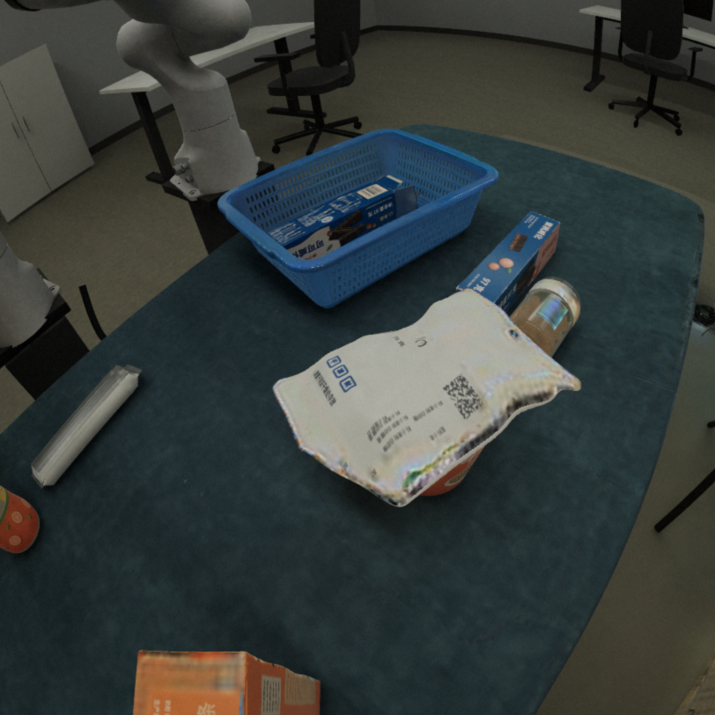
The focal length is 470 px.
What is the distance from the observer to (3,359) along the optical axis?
24.57 inches

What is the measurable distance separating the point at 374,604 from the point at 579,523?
0.668 feet

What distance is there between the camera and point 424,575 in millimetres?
378

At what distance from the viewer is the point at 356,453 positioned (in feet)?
1.03

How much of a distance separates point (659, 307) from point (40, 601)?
0.85m

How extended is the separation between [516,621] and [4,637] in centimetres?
52.5

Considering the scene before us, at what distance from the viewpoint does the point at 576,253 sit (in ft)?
2.10

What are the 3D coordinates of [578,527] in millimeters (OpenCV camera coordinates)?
(209, 158, 385)

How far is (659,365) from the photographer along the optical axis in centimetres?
48.9

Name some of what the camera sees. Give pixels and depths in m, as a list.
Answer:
- wrapped biscuit pack [55, 462]: 0.456 m
- blue basket [314, 274]: 0.537 m
- blue cookie box [507, 275]: 0.542 m

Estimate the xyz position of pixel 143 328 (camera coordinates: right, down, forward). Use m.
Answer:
(-0.316, -0.042, 0.635)

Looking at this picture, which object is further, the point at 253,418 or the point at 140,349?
the point at 140,349

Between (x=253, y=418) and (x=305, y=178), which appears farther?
(x=305, y=178)

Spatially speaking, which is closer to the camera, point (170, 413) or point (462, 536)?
point (462, 536)

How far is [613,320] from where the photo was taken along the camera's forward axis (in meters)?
0.54

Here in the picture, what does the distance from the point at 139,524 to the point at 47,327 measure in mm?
449

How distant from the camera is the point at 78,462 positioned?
1.604 ft

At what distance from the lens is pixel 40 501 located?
1.491ft
